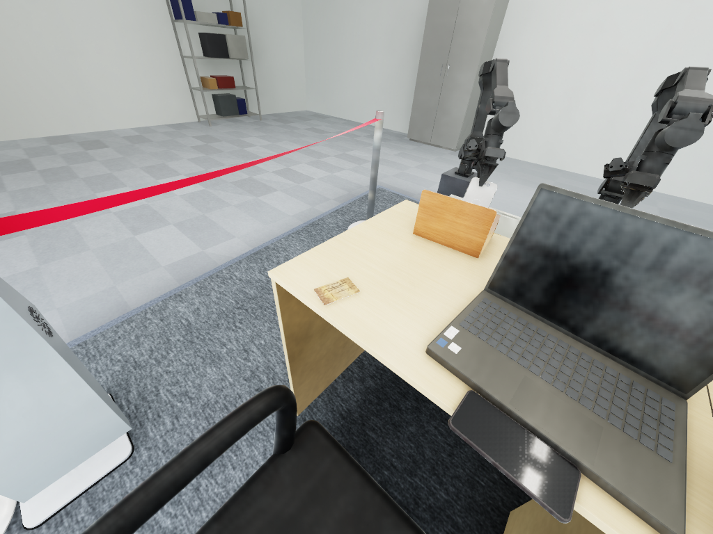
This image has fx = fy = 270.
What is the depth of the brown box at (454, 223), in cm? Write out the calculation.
Real size ≈ 20.2 cm
Opposite edges: (417, 211), (492, 236)
Size in pixels = √((492 − 417)² + (236 − 211)²) = 79 px
Distance = focal length × real size / size in pixels = 270 × 20.2 / 79 = 69.0 cm
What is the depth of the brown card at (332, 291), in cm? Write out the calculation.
Real size ≈ 8.5 cm
Opposite edges: (318, 297), (354, 284)
Size in pixels = √((354 − 318)² + (297 − 284)²) = 38 px
Distance = focal length × real size / size in pixels = 270 × 8.5 / 38 = 60.4 cm
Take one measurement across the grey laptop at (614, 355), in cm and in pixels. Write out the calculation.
Real size ≈ 35.8 cm
Opposite edges: (551, 447), (702, 228)
Size in pixels = √((702 − 551)² + (447 − 228)²) = 266 px
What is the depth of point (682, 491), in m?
0.319
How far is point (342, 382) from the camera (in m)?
1.167
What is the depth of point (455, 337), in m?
0.478
